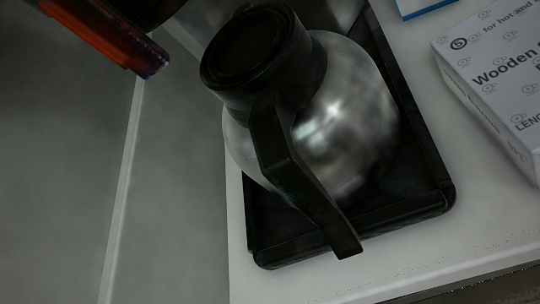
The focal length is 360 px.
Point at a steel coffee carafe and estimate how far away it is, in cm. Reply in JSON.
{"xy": [333, 112], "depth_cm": 28.3}
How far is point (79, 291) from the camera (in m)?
0.28
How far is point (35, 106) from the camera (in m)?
0.31
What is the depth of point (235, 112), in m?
0.30
